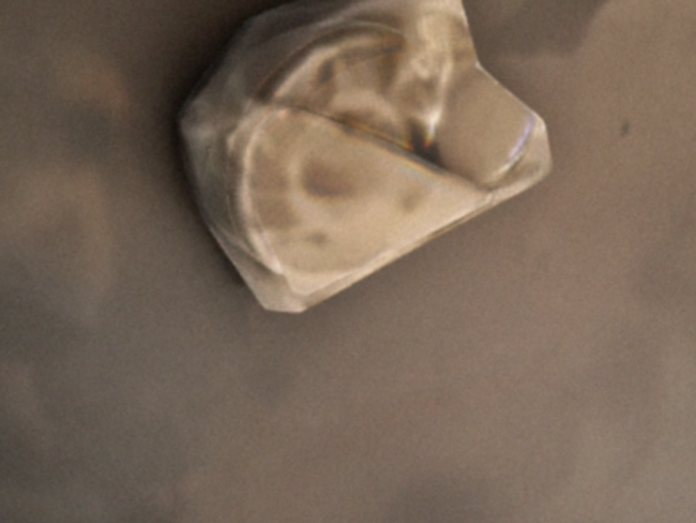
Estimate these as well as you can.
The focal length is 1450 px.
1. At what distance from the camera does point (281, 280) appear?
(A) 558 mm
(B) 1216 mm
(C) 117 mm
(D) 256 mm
D
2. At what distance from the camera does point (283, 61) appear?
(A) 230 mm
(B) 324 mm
A
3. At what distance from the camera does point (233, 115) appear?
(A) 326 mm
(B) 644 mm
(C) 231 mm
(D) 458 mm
C
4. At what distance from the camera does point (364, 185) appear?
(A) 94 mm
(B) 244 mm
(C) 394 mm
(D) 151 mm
B
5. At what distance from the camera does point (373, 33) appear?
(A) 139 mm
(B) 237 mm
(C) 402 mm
B
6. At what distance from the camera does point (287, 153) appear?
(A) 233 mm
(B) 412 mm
A
